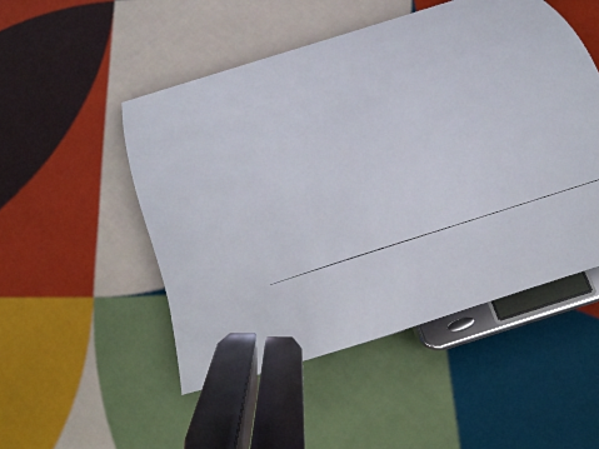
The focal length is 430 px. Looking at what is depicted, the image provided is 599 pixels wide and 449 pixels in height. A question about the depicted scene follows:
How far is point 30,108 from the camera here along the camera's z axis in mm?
228

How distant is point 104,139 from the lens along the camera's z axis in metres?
0.222

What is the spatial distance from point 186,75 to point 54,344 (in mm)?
150

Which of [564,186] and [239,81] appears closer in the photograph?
[564,186]

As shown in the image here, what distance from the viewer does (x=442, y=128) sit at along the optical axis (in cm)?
18.5

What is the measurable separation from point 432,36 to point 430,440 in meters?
0.182

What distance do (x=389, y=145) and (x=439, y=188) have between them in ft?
0.092

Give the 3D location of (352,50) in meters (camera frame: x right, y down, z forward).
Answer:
(0.025, -0.085, 0.208)

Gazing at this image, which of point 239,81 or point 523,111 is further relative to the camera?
point 239,81

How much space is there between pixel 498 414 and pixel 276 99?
0.558 ft

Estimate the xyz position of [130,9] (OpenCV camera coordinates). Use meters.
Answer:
(-0.094, -0.120, 0.237)

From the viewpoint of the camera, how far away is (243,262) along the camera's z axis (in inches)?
7.30

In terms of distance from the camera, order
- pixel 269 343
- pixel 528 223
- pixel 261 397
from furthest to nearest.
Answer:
pixel 528 223 > pixel 269 343 > pixel 261 397

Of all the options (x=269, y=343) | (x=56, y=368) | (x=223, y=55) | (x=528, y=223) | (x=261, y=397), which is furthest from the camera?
(x=223, y=55)

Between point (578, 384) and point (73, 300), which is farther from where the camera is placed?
point (73, 300)

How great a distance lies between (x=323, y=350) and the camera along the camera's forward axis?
6.81 inches

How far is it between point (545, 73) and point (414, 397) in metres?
0.151

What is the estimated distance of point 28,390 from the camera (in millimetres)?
198

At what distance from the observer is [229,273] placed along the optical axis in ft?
0.611

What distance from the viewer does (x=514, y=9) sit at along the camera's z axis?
20.3cm

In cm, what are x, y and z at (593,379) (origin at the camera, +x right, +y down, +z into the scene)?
(12.6, 6.6, 18.4)

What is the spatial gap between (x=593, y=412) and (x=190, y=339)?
174mm

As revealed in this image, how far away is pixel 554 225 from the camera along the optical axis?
0.177 metres
